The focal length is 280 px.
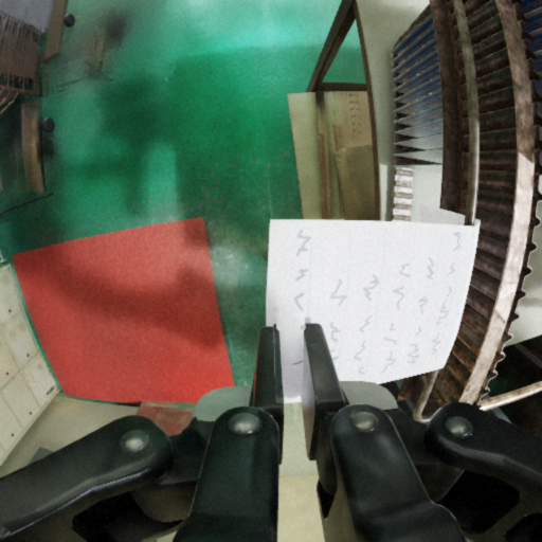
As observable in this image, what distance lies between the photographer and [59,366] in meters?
1.39

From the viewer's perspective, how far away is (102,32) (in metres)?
0.83

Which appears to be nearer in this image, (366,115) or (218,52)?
(366,115)

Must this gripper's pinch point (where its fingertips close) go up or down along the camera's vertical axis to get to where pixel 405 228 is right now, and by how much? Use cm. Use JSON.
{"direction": "up", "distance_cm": 4.1}

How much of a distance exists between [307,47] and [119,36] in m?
0.88

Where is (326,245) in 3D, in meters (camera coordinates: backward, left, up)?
(-0.088, -0.018, 0.008)

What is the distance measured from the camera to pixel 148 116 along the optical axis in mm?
990

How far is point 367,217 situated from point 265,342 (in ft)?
2.21

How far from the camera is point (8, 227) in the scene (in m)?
1.12

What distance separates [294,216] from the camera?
44.28 inches

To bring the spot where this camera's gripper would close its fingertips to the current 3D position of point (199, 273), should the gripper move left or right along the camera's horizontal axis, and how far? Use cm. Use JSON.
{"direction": "left", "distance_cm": 31.7}

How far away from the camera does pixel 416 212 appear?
1.068ft

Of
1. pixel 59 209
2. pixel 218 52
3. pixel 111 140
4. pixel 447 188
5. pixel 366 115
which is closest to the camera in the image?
pixel 447 188

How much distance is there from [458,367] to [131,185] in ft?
4.13

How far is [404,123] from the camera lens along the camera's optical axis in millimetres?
277

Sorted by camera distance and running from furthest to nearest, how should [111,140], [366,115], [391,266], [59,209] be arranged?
[59,209] → [111,140] → [366,115] → [391,266]

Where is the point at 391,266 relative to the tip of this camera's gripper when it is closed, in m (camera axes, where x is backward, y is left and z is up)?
(-0.005, -0.037, 0.028)

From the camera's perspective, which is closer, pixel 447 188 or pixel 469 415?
pixel 469 415

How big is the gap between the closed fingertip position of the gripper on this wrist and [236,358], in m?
1.32

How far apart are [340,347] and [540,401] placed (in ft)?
4.21

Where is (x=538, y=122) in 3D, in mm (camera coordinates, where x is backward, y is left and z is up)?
(-88, -147, 82)

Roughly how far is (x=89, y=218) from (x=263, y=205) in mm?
827

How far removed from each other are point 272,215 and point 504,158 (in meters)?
1.03

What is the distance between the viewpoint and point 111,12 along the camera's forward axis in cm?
79.3

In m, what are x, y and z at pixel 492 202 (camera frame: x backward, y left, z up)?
(-0.136, -0.141, 0.043)

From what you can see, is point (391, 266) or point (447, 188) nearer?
point (391, 266)

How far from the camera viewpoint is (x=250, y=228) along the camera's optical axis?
1140mm
